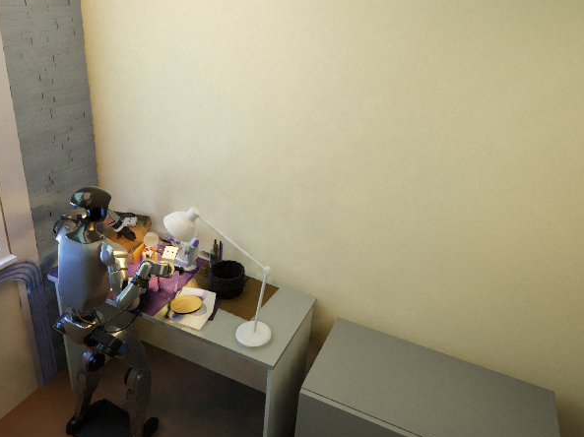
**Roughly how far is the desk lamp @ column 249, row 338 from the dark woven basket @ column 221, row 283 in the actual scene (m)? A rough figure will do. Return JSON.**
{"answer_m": 0.3}

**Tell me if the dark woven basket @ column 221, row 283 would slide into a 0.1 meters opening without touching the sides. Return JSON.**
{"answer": false}

